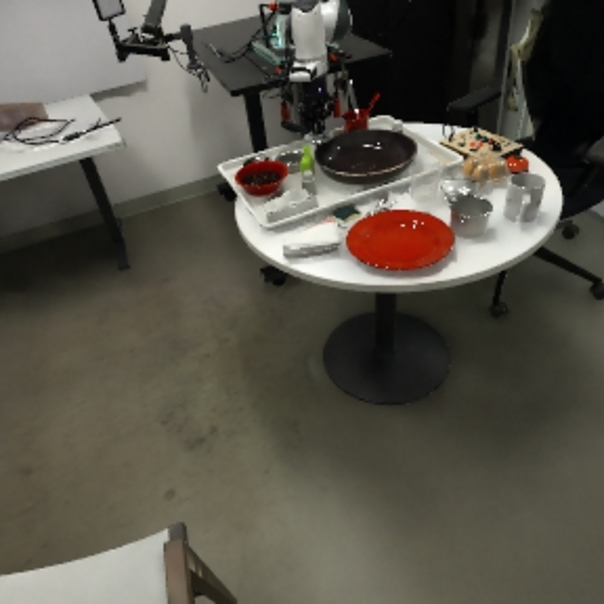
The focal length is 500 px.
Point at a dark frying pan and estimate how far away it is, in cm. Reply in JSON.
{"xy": [372, 152], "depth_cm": 162.1}
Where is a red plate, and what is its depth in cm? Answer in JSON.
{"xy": [422, 242], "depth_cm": 123.0}
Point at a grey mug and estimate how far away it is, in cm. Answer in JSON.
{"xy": [523, 200], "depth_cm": 117.7}
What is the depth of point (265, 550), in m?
1.443
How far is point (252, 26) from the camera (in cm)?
233.4
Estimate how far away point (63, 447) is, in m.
1.811
